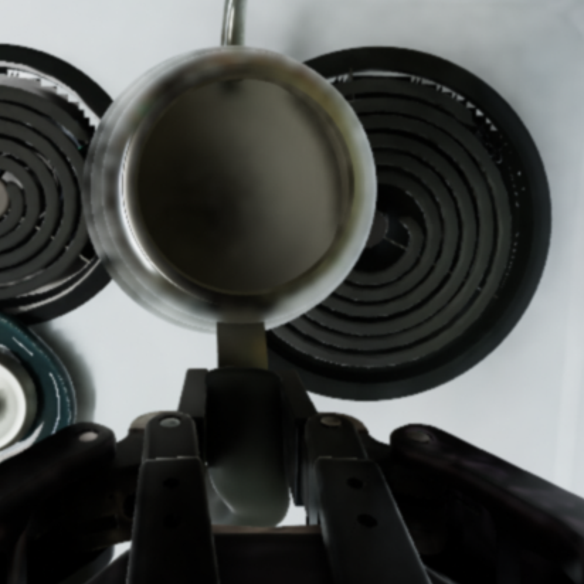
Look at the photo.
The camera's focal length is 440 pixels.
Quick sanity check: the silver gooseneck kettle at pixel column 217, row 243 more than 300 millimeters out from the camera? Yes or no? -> No.
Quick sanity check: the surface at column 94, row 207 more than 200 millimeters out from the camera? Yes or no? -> No.
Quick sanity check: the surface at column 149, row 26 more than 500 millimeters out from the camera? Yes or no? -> No.
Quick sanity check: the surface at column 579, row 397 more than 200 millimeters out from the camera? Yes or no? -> Yes.
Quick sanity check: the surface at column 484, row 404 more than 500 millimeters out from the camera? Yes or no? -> No.
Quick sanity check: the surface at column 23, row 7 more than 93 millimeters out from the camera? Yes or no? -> Yes.
